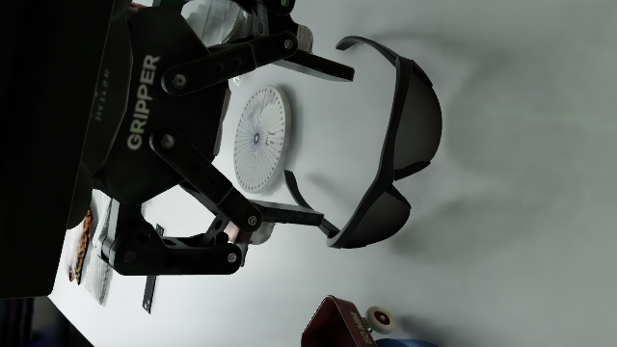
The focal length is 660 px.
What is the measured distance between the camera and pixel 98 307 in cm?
102.1

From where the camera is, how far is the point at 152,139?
0.268 metres

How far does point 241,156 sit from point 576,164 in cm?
37.3

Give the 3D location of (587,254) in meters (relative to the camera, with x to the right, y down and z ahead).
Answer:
(0.134, 0.039, 0.317)

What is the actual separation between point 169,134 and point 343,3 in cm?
31.0

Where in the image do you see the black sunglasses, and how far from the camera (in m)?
(411,118), 0.398 m

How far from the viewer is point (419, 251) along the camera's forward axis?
0.418 m

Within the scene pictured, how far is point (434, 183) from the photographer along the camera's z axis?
1.365 ft

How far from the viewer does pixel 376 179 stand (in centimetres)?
39.8

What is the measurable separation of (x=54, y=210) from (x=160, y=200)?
693 mm

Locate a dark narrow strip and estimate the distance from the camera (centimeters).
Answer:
[148,291], 83.0 centimeters

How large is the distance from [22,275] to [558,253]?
25.8cm

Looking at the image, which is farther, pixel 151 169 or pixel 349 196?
pixel 349 196

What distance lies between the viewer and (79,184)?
18.6cm

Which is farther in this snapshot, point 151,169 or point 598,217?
point 598,217

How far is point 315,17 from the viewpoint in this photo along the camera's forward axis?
577 mm

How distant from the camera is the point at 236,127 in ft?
2.244

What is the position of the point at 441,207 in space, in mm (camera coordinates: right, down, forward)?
(82, 21, 408)

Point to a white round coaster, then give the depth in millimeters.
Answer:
[252, 161], 623 millimeters

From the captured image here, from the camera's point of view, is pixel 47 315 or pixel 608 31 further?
pixel 47 315
